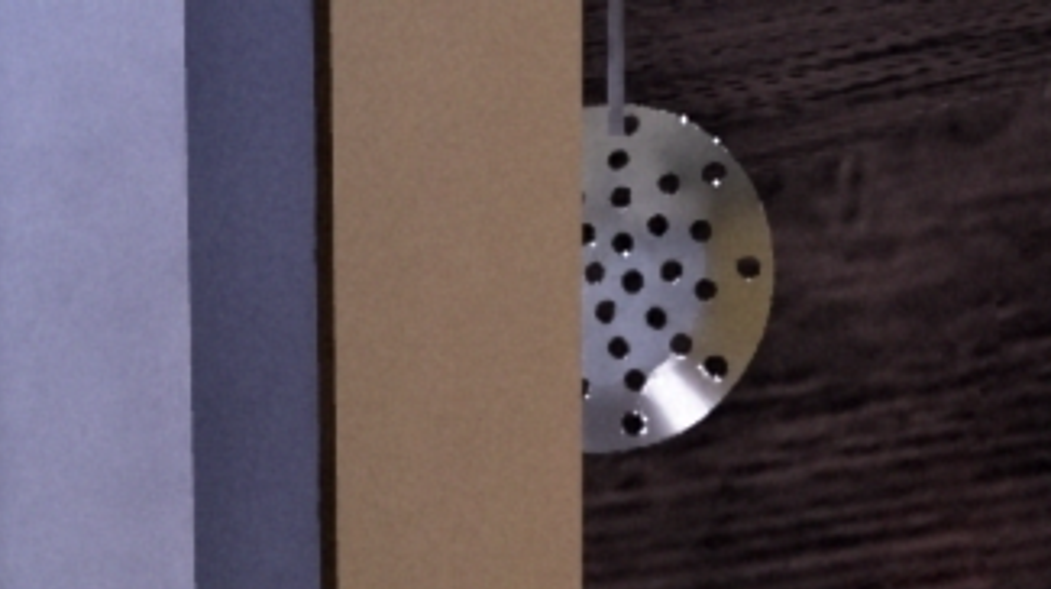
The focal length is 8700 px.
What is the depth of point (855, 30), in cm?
126.4
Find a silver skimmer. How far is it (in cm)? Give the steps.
Location: (687, 144)
Edges: (591, 226), (769, 226)
Size in pixels = 769 − 591 = 178 px
Physical size ≈ 2.5 cm
Depth = focal length × physical size / size in pixels = 8700 × 2.5 / 178 = 122.2 cm
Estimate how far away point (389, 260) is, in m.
0.811
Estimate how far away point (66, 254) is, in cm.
76.7
